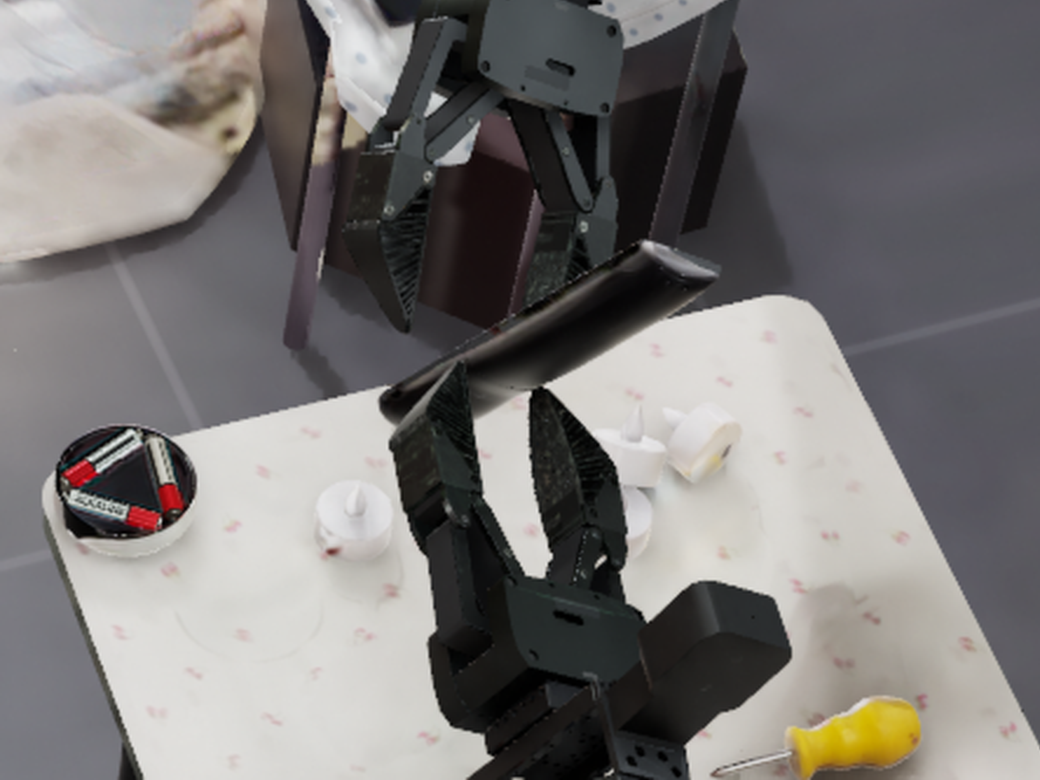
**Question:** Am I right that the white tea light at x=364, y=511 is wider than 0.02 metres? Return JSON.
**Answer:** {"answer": true}

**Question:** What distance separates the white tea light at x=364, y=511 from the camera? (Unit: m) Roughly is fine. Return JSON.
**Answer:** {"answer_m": 2.2}

